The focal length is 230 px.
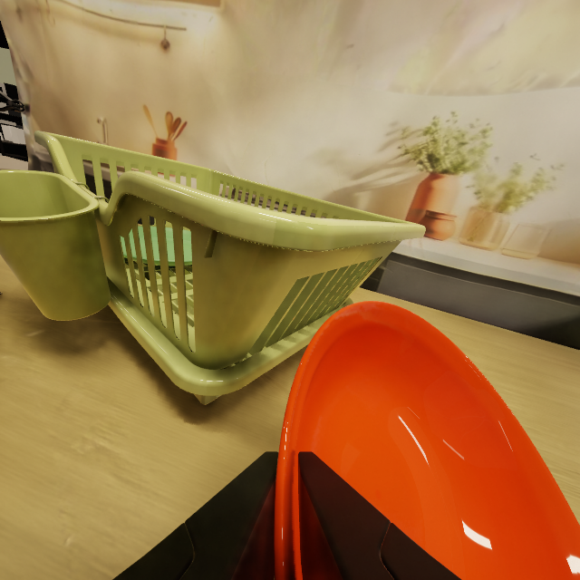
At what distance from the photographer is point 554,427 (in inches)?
11.82

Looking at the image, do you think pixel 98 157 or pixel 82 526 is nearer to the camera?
pixel 82 526

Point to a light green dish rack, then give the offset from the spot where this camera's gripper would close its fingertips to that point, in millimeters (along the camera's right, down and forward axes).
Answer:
(256, 310), offset (-21, -39, 82)

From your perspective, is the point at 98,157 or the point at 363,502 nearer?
the point at 363,502

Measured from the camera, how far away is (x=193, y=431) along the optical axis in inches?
7.90

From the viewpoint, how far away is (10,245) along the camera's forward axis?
0.508ft

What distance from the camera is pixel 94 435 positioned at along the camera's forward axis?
182 millimetres

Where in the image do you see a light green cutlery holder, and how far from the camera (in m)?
(52,220), 0.155 m

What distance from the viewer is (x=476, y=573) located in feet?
0.325

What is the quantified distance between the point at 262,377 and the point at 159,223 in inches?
7.61

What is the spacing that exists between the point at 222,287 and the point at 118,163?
0.406 meters

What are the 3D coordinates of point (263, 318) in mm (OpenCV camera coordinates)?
(-19, 20, 165)

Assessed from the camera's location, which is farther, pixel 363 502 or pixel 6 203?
pixel 6 203

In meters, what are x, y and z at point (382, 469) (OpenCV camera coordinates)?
(0.044, 0.085, 0.111)

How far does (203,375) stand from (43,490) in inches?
4.53

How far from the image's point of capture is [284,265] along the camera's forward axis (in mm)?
127

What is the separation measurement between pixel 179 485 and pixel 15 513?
88 mm

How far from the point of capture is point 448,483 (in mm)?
120

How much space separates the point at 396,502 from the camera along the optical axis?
0.105m
